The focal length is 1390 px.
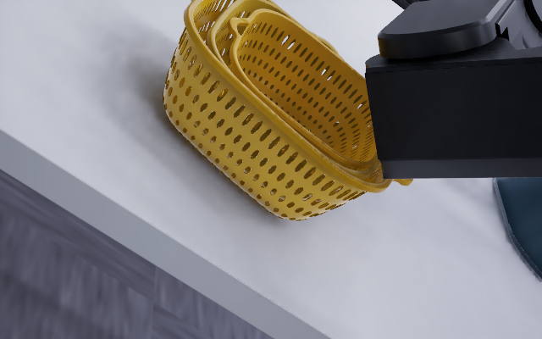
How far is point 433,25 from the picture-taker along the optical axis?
3.117ft

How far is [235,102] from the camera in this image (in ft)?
3.16

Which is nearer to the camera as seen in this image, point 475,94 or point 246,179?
point 475,94

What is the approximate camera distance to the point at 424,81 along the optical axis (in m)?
0.93

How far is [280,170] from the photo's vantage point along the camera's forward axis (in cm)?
97.8

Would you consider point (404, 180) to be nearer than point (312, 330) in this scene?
No

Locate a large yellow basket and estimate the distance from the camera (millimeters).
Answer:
[199,15], 1049 millimeters

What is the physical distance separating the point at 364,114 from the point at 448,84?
198 millimetres

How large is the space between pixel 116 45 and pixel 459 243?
1.245 feet

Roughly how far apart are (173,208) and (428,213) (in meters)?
0.38

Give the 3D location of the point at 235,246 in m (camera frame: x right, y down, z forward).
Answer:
(-0.025, 0.052, 0.952)

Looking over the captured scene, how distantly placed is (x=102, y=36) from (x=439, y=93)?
0.909 ft

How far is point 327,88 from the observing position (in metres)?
1.12

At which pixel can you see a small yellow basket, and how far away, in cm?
[235, 65], 99.8 cm

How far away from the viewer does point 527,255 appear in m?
1.33

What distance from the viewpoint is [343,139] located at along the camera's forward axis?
1122 mm

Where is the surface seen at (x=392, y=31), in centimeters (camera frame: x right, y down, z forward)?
(8.3, -9.4, 95.5)

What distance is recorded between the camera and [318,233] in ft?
3.48
